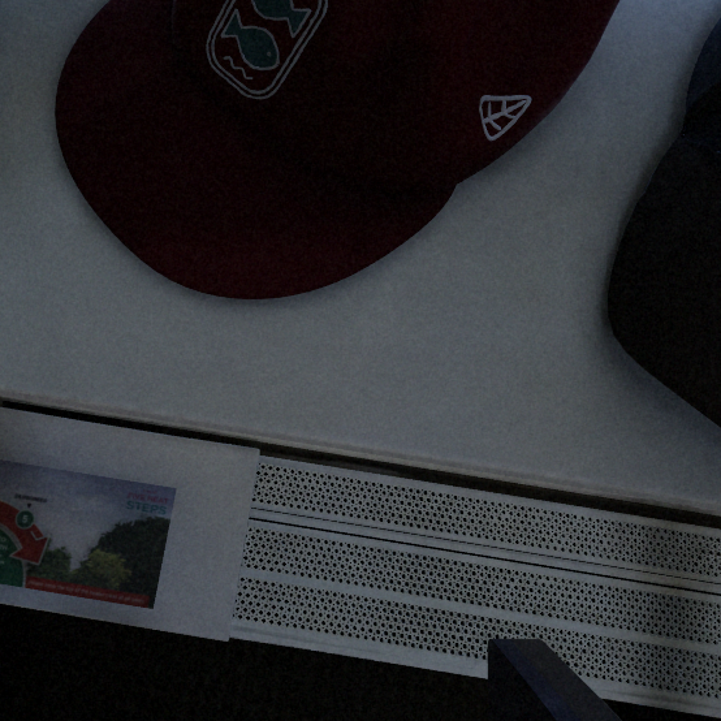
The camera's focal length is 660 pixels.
Depth aside, aligning with the spot at pixel (522,237) needs a move of 0.122 meters to the right and 0.120 meters up.
Depth aside, aligning with the spot at pixel (182,147) needs a move of 0.032 meters to the left and 0.156 meters up.
Depth aside, aligning with the spot at pixel (590,73) needs a move of 0.164 meters to the right and 0.206 meters up.
The axial distance from the jaws to the spot at pixel (590,73) is 0.199 meters.
The spot at pixel (182,147) lies ahead of the gripper tips, along the gripper axis, by 0.164 meters.
